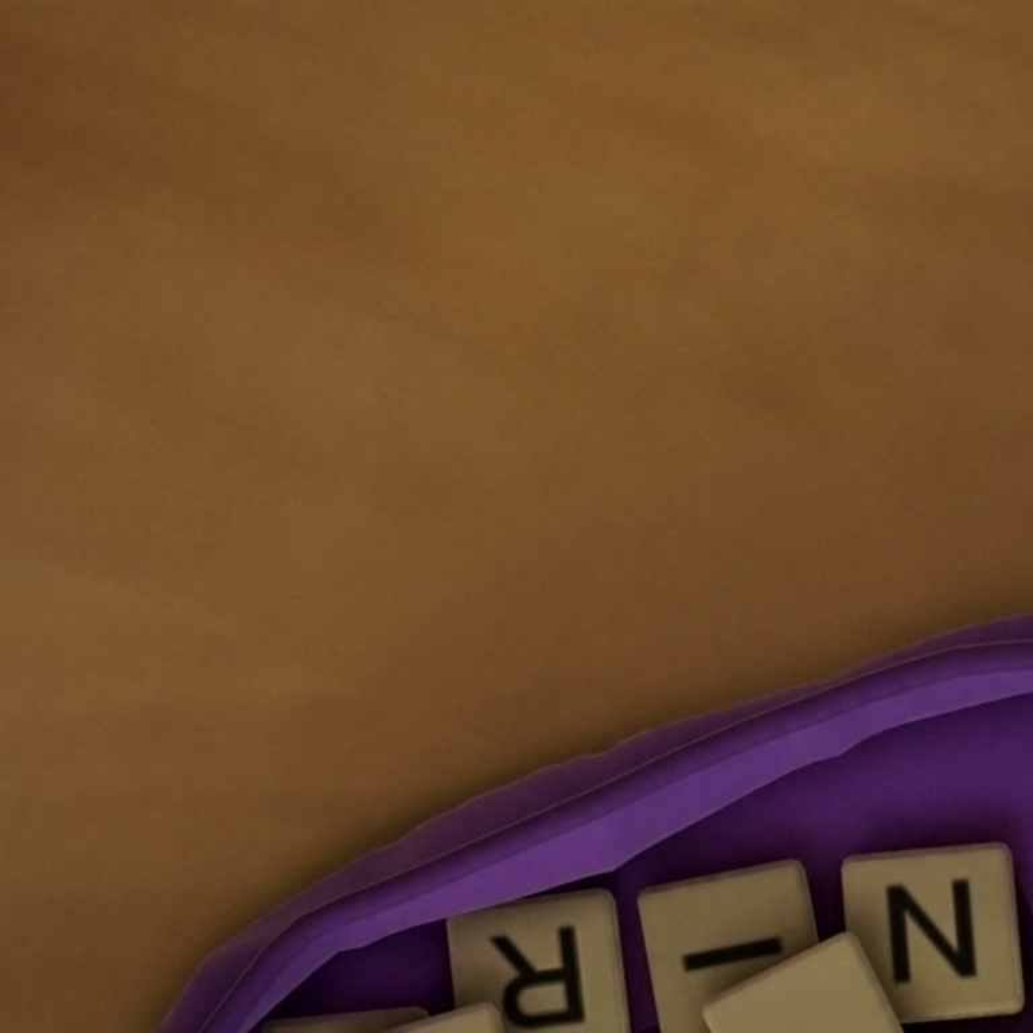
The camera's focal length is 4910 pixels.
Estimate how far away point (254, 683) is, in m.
0.582
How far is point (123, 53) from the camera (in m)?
0.604
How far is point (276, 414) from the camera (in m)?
0.590
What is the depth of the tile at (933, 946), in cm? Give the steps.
Physical span ≈ 1.9 cm
Endpoints: (925, 848), (940, 1020)
Span in the image = √((940 − 925)² + (1020 − 848)²) = 173 px
Depth = focal length × physical span ÷ span in the image = 4910 × 1.9 ÷ 173 = 53.9 cm
